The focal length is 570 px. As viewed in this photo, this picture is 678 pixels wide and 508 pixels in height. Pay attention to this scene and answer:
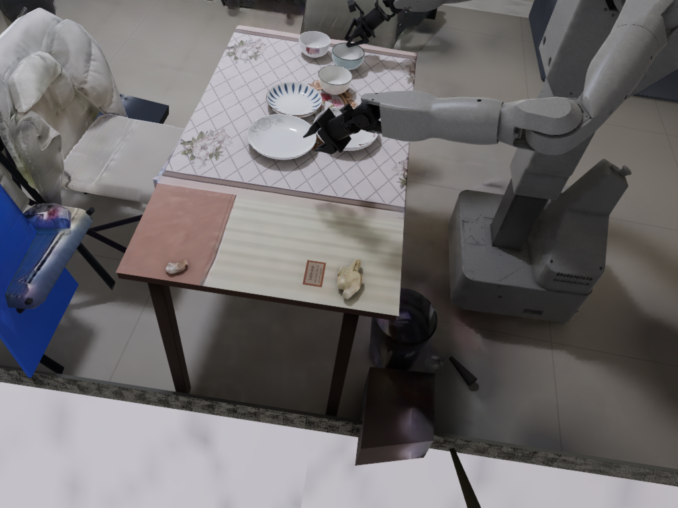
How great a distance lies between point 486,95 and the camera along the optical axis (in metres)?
3.383

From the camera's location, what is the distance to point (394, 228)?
1.583 m

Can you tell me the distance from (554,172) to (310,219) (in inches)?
35.04

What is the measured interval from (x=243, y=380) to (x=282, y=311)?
0.326m

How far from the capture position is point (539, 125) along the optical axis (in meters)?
1.217

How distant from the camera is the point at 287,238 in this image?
1.521 metres

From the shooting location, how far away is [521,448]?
75.05 inches

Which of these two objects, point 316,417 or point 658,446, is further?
point 658,446

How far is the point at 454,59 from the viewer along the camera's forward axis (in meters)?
3.612

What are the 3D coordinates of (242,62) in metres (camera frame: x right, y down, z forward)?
(-0.344, -0.681, 2.033)

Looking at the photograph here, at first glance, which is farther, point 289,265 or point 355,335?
point 355,335

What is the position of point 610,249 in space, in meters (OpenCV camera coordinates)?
(1.265, -0.023, 2.664)

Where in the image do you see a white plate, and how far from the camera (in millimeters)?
(279,140), 1765 millimeters

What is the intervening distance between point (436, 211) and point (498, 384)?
2.968 ft

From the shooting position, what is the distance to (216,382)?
2.040 meters

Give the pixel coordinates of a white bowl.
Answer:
(316, 45)

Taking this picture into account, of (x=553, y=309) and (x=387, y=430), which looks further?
(x=553, y=309)

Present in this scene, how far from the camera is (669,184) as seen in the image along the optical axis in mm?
3016

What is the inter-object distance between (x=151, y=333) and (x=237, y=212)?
82.7cm
